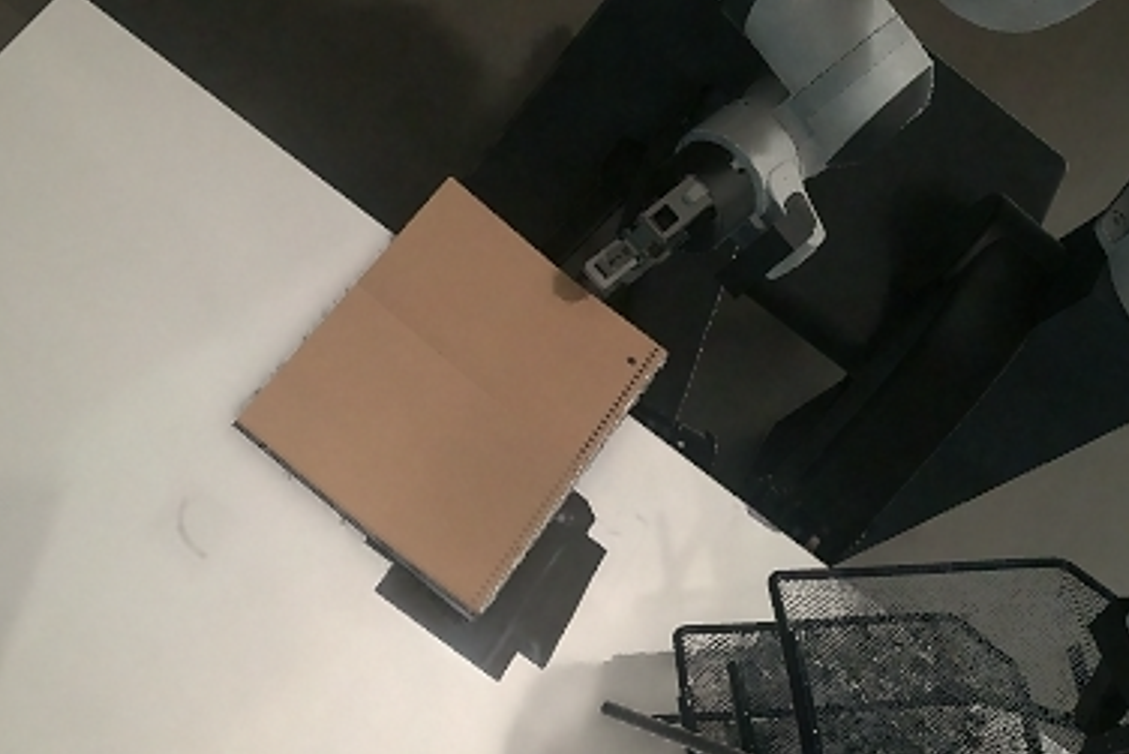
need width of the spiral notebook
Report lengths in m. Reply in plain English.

0.20 m

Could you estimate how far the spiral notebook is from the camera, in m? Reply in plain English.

Somewhere near 1.21 m.

